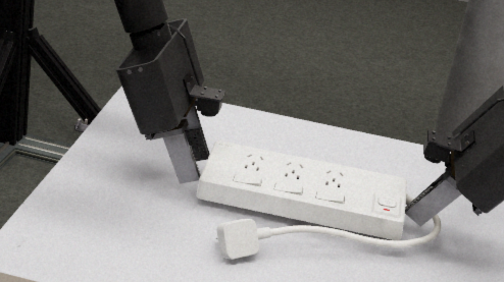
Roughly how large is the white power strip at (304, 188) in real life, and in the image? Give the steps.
Actual size ≈ 21.5 cm
Edges: (204, 167), (404, 210)
Apparent size = √((404 - 204)² + (210 - 167)²) = 205 px
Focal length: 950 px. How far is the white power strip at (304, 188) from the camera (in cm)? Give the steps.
Distance from the camera = focal length · actual size / apparent size = 950 · 21.5 / 205 = 99.6 cm
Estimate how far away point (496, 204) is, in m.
0.896
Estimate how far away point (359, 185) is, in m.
1.014
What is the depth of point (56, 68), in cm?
234.6
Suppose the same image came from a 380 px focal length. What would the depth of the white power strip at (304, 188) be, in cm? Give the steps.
Distance from the camera = focal length · actual size / apparent size = 380 · 21.5 / 205 = 39.9 cm
